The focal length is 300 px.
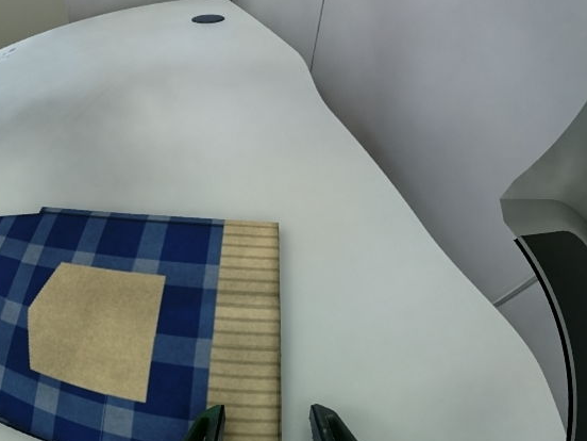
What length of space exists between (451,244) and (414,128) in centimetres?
11.7

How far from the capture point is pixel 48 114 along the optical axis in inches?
8.60

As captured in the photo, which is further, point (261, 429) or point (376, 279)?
point (376, 279)

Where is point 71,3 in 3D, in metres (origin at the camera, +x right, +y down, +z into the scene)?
(-0.453, -0.461, 0.374)

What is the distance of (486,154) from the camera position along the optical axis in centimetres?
20.0

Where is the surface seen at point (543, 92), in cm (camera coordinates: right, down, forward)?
(17.3, -8.2, 13.7)

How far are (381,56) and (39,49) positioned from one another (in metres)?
0.562

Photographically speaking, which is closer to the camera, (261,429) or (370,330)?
(261,429)

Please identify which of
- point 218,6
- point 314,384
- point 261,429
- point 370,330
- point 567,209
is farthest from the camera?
point 218,6

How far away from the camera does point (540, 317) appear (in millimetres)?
171

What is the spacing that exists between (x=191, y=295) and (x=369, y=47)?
1.019 feet

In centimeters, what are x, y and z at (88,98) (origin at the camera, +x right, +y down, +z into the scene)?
(-21.3, -12.9, 24.0)

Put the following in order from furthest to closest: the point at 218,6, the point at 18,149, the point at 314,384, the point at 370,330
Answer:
the point at 218,6
the point at 18,149
the point at 370,330
the point at 314,384

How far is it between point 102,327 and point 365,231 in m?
0.166

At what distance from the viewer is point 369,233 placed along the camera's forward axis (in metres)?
0.193

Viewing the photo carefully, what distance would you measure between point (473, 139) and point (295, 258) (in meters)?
0.176

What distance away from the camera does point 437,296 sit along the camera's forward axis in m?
0.173

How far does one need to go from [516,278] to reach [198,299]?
234 millimetres

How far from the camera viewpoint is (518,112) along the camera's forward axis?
0.532ft

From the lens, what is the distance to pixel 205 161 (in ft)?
0.682

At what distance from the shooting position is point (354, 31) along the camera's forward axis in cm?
30.2

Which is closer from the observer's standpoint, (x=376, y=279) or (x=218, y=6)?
(x=376, y=279)

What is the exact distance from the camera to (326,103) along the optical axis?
0.410 meters
